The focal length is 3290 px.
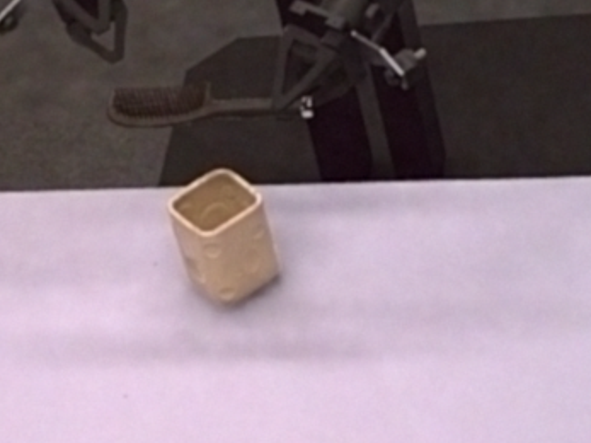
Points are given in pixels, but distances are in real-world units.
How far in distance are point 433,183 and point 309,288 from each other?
0.19 metres

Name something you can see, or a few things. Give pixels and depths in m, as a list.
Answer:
- beige square cup (217, 220): 3.486 m
- white board (394, 346): 3.366 m
- dark brown comb (179, 116): 3.311 m

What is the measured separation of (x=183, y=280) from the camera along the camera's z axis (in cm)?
350.5

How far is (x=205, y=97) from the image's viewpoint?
3.32m

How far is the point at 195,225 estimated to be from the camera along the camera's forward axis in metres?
3.47

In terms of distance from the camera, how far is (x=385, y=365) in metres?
3.35

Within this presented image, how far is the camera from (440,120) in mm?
4211

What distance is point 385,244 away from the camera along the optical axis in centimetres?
348.3

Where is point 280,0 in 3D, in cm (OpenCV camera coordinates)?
(-1.8, -26.3, 392.1)

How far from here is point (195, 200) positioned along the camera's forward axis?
3454 millimetres

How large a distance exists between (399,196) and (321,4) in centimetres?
28.6

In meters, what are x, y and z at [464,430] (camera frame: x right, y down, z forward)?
(0.167, 0.206, 3.258)

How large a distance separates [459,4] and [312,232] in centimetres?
132.3

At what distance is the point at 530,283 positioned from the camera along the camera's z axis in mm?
3392
